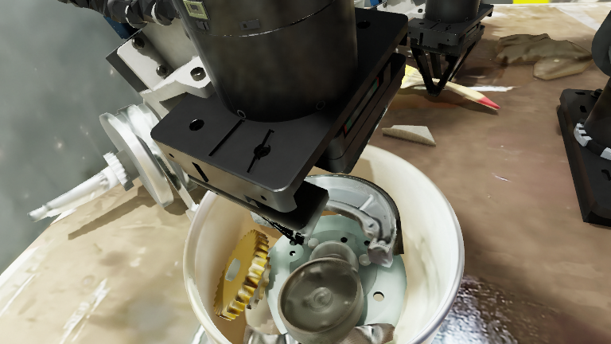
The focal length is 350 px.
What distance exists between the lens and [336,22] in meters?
0.104

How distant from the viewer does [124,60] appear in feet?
0.547

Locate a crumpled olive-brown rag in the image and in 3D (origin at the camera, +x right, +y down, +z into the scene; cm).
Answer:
(555,53), at (36.5, -17.3, 50.9)

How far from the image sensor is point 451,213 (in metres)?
0.219

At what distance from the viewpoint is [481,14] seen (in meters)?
0.393

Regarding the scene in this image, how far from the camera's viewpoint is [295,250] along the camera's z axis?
0.885 ft

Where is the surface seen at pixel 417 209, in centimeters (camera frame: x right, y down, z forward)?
(8.7, 2.9, 27.0)

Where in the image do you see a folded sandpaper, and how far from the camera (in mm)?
(409, 134), 405 mm

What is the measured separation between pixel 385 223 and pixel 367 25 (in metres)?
0.150

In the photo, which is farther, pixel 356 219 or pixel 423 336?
pixel 356 219

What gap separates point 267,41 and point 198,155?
46 millimetres

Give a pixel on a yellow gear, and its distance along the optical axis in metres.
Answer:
(254, 264), 0.229 metres

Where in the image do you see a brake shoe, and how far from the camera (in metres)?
[371, 207], 0.275 metres

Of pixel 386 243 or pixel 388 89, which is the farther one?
pixel 386 243

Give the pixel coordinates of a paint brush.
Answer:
(456,87)

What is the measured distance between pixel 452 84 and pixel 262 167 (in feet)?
1.340

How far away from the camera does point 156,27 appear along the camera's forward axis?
0.527 feet

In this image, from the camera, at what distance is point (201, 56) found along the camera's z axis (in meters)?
0.113

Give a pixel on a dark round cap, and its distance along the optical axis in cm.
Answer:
(303, 309), 21.5 cm

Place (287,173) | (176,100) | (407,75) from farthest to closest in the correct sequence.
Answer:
(407,75), (176,100), (287,173)

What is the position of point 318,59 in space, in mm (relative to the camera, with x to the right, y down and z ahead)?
(4, -35, 107)

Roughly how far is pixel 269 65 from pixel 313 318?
16.0 centimetres

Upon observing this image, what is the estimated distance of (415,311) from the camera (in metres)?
0.256
